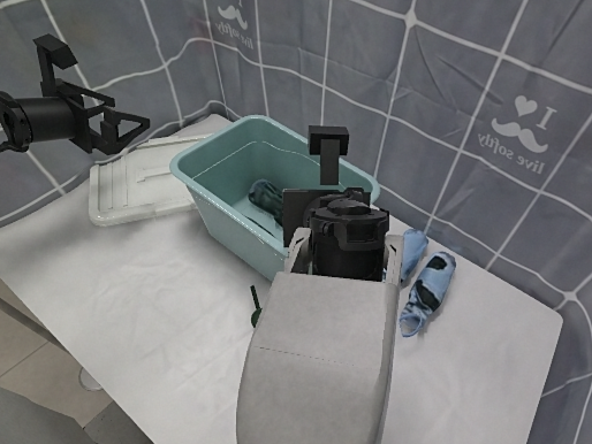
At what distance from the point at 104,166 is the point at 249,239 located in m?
0.465

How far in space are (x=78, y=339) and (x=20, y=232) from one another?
0.289 m

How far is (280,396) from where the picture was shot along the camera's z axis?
0.654 feet

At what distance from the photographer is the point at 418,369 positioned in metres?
0.552

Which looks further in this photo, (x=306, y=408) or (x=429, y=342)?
(x=429, y=342)

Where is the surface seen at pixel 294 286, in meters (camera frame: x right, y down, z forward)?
(0.001, 0.047, 0.245)

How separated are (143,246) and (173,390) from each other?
0.983 feet

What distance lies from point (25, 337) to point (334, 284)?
158.2cm

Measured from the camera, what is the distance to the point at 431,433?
1.603 feet

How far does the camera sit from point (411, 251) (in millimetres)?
656

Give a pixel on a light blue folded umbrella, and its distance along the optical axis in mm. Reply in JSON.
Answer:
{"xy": [434, 270], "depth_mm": 624}

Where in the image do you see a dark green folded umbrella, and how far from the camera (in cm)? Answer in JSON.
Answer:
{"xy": [266, 203], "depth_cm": 75.3}

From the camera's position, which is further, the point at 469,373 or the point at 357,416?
the point at 469,373

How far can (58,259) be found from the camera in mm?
718

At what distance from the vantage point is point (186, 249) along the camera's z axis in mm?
729

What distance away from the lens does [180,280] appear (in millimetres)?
681

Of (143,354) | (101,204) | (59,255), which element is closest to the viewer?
(143,354)

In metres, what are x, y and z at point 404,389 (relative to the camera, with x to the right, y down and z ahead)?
(0.180, 0.276, 0.533)

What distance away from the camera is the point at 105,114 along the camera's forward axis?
1.843ft
